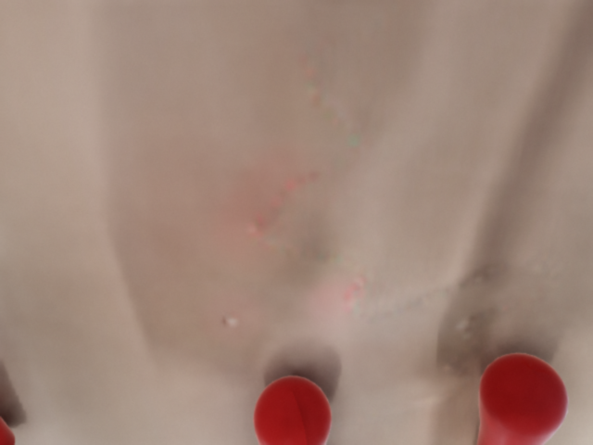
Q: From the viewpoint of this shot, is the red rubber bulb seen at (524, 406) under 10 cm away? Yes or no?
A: Yes
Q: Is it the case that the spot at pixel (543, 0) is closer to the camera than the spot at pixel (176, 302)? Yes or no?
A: Yes
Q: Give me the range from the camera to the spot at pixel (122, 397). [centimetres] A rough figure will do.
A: 10 cm
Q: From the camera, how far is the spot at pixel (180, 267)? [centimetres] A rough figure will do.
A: 9 cm
